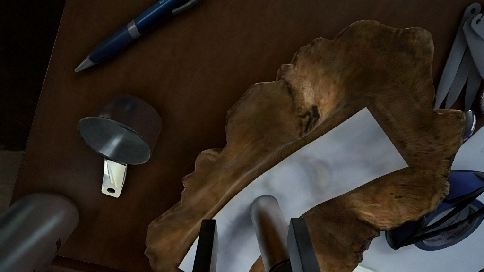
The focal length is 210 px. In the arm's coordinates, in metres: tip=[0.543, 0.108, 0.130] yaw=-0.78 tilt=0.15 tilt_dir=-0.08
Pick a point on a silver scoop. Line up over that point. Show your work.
Silver scoop: at (118, 135)
Where the gripper would land: (238, 157)
Error right in the picture: about -0.103 m
Error up in the picture: about 0.016 m
Picture right, in the arm's axes = (cos(yaw), sin(yaw)) = (cos(-0.78), sin(-0.78)) = (0.711, -0.703)
Picture up, in the arm's axes = (-sin(yaw), cos(yaw)) = (0.703, 0.711)
Move = error right * picture right + error up * picture up = -0.103 * (0.711, -0.703) + 0.016 * (0.703, 0.711) = (-0.062, 0.084) m
New position = tip + move = (0.543, 0.108) + (-0.062, 0.084) = (0.481, 0.192) m
Distance to move = sqrt((-0.062)^2 + 0.084^2) = 0.104 m
Already lined up (within 0.02 m)? 0.104 >= 0.02, so no
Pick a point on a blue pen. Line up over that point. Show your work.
Blue pen: at (115, 46)
Where the gripper would land: (238, 157)
Error right in the picture: about -0.087 m
Error up in the picture: about 0.087 m
Picture right, in the arm's axes = (cos(yaw), sin(yaw)) = (cos(-0.78), sin(-0.78)) = (0.711, -0.703)
Picture up, in the arm's axes = (-sin(yaw), cos(yaw)) = (0.703, 0.711)
Move = error right * picture right + error up * picture up = -0.087 * (0.711, -0.703) + 0.087 * (0.703, 0.711) = (-0.001, 0.123) m
New position = tip + move = (0.543, 0.108) + (-0.001, 0.123) = (0.542, 0.231) m
Distance to move = sqrt((-0.001)^2 + 0.123^2) = 0.123 m
Already lined up (within 0.02 m)? 0.123 >= 0.02, so no
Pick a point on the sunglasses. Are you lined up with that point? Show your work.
Sunglasses: at (472, 187)
Where the gripper would land: (238, 157)
Error right in the picture: about 0.253 m
Error up in the picture: about -0.054 m
Picture right, in the arm's axes = (cos(yaw), sin(yaw)) = (cos(-0.78), sin(-0.78)) = (0.711, -0.703)
Picture up, in the arm's axes = (-sin(yaw), cos(yaw)) = (0.703, 0.711)
Move = error right * picture right + error up * picture up = 0.253 * (0.711, -0.703) + (-0.054) * (0.703, 0.711) = (0.142, -0.216) m
New position = tip + move = (0.543, 0.108) + (0.142, -0.216) = (0.685, -0.108) m
Distance to move = sqrt(0.142^2 + (-0.216)^2) = 0.258 m
Lined up (within 0.02 m)? 0.258 >= 0.02, so no
